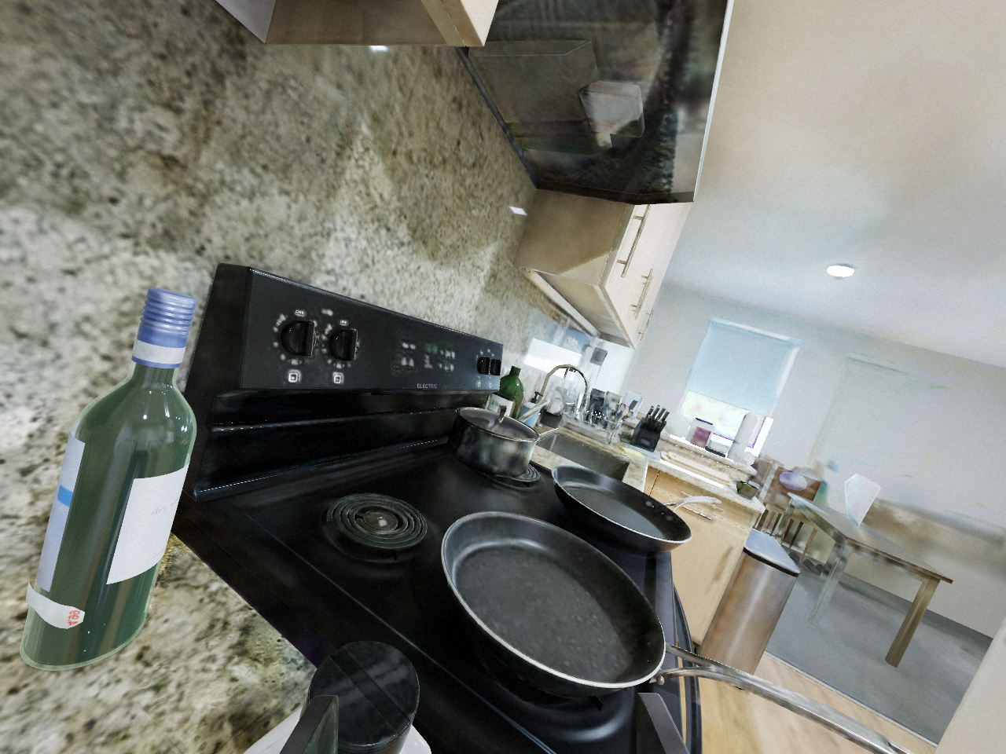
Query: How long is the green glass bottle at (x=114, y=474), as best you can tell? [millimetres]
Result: It's 307mm long.
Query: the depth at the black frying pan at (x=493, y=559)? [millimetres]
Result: I'd estimate 516mm.
